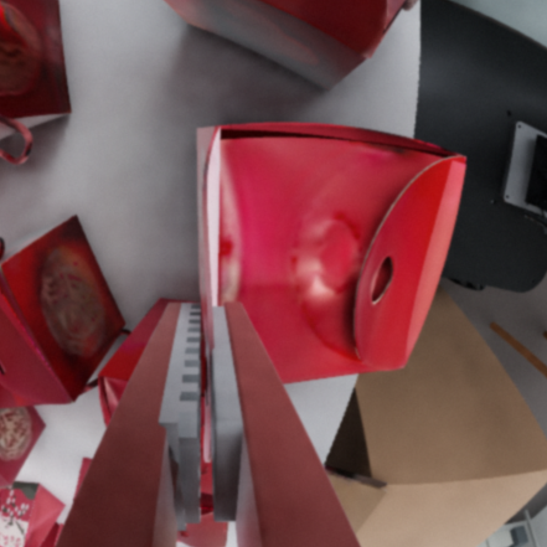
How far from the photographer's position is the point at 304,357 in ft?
0.394

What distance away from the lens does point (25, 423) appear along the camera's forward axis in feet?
0.866

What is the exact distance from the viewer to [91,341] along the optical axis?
0.190 meters

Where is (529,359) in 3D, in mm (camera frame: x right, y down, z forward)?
(829, 220, 858)

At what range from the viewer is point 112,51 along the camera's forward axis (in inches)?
6.30

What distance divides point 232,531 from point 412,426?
0.294 metres

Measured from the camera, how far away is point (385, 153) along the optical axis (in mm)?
94

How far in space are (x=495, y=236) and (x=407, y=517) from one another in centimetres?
56.9

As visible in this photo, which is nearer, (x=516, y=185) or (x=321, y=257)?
(x=321, y=257)

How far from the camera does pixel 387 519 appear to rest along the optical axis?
1.165 ft

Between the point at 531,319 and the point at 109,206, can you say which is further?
the point at 531,319

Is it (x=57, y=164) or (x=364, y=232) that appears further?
(x=57, y=164)

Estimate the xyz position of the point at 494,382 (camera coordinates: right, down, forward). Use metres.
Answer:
(0.400, 0.169, 0.498)

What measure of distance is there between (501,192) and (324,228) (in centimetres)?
68.8

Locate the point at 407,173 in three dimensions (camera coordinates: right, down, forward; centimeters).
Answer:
(4.1, -3.2, 9.7)

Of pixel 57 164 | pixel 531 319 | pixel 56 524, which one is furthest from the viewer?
pixel 531 319

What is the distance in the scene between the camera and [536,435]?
38.3cm

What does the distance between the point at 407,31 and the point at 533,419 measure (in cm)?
56.7

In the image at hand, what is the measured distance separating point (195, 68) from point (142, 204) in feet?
0.296

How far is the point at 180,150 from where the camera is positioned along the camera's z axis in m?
0.188

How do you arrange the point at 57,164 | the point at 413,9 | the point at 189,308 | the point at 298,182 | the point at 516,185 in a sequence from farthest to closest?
1. the point at 516,185
2. the point at 57,164
3. the point at 413,9
4. the point at 298,182
5. the point at 189,308

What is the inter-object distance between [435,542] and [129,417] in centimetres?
64.1

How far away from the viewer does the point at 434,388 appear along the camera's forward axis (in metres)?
0.478
